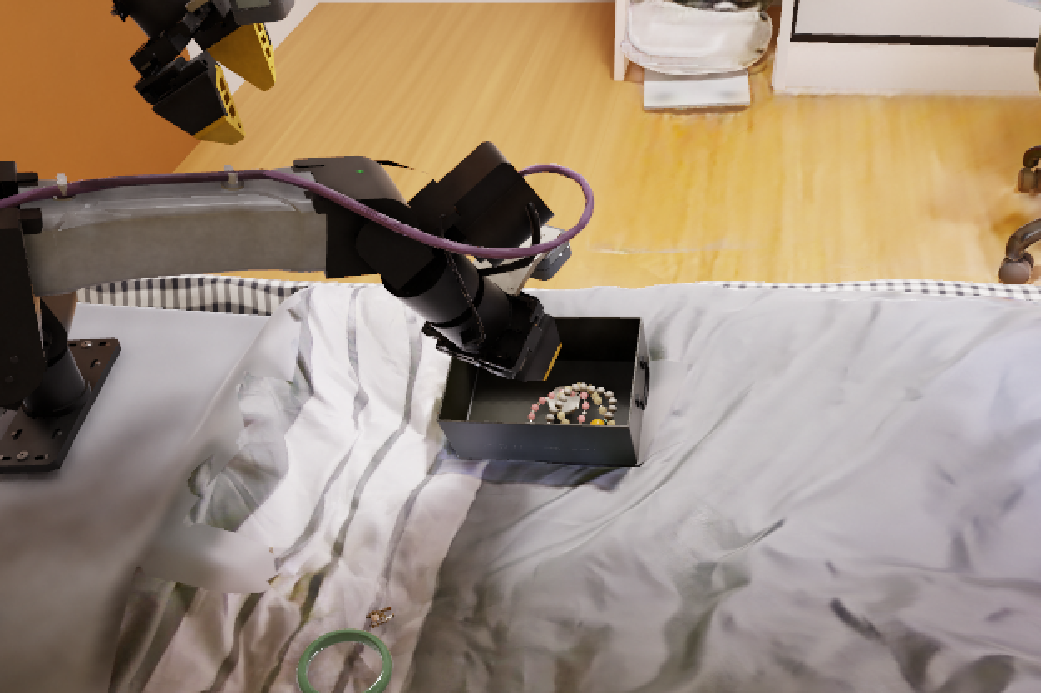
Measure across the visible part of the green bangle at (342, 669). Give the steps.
Physical size ≈ 7.5 cm
Edge pixels: (296, 669), (392, 669)
Size in pixels = 392 − 296 = 96 px
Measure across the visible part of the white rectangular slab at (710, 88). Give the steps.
Physical size ≈ 27.2 cm
Edge pixels: (643, 88), (747, 88)
Size in pixels = 747 − 643 = 104 px
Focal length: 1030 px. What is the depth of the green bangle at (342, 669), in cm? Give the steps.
Depth = focal length × physical size / size in pixels = 1030 × 7.5 / 96 = 80.5 cm
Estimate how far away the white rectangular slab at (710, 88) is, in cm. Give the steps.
Depth = focal length × physical size / size in pixels = 1030 × 27.2 / 104 = 269.4 cm
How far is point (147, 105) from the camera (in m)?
2.51
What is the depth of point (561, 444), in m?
0.95
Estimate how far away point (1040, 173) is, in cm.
221.0
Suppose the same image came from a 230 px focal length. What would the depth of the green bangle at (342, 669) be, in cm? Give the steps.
Depth = focal length × physical size / size in pixels = 230 × 7.5 / 96 = 18.0 cm
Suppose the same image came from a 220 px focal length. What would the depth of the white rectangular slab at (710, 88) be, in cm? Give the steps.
Depth = focal length × physical size / size in pixels = 220 × 27.2 / 104 = 57.5 cm
